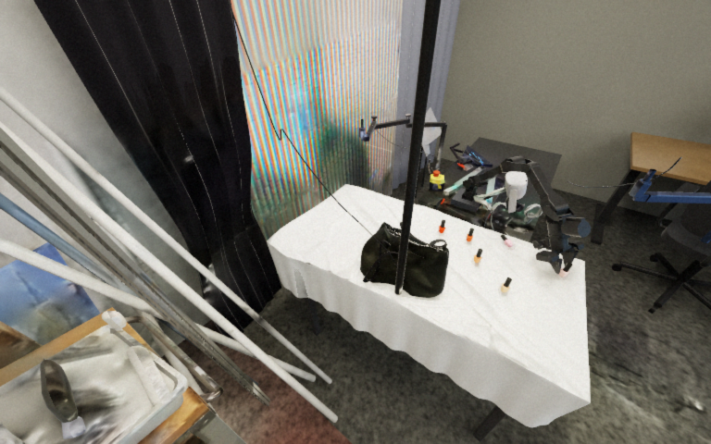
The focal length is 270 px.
**Is the distance from the camera to pixel (x=279, y=413) smaller than the distance from the camera to pixel (x=290, y=166)? Answer yes or no.**
yes

**Could you estimate how far pixel (x=395, y=4) is from the camera? Use cm. Digits only.**
189

**distance pixel (x=279, y=413) and pixel (x=395, y=4)
Use cm. Digits only.**
264

